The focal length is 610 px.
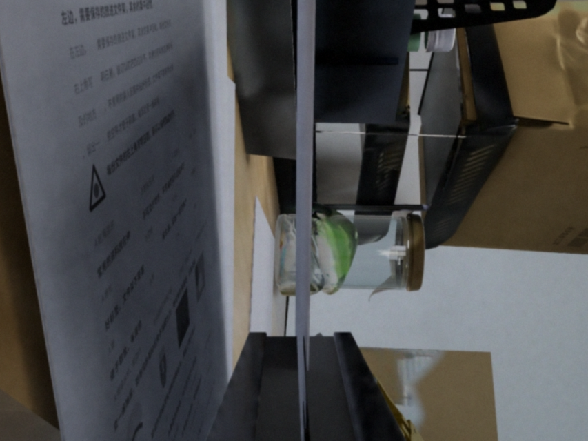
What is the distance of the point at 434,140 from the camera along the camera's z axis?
0.890 metres

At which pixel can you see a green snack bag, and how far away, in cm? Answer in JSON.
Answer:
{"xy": [320, 212], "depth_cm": 81.1}

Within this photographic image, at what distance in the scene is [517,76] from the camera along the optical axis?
28.16 inches

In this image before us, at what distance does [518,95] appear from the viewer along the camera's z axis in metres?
0.701

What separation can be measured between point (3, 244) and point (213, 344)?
210 mm

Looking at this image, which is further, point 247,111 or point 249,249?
point 249,249

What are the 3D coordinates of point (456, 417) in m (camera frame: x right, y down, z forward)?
(0.528, 0.638, 1.983)

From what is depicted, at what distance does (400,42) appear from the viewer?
463mm

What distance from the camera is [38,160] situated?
0.129 metres

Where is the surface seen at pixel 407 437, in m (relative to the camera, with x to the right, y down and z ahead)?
(0.122, 0.233, 0.653)

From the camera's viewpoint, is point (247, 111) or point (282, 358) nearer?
point (282, 358)

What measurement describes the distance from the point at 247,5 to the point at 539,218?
645 mm

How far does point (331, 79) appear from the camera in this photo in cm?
49.9

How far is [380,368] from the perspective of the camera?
206.2 centimetres

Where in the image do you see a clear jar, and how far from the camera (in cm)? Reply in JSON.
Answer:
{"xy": [369, 238], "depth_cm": 78.2}

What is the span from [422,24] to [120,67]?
0.489m

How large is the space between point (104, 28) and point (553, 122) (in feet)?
2.064

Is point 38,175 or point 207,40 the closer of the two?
point 38,175

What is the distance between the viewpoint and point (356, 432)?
0.101 m

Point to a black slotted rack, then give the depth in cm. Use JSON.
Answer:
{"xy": [465, 143], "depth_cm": 71.6}
